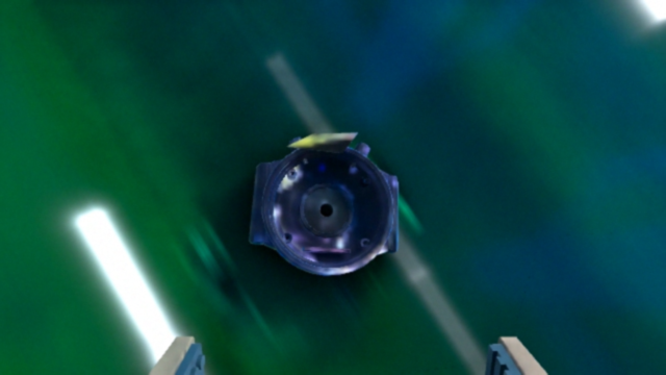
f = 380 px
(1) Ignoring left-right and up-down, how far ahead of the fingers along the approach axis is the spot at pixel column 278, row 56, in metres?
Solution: 0.068m forward.
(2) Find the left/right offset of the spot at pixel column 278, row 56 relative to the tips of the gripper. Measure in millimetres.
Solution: Should be 24mm to the left.
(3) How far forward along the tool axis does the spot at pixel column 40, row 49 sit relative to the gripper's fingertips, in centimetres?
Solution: Looks like 5.2cm.
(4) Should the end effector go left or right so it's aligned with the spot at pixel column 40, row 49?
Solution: The answer is left.
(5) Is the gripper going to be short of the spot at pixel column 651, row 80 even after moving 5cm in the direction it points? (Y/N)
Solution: Y
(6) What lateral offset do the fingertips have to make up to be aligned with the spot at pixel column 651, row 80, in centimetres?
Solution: 14.8cm to the right, roughly.
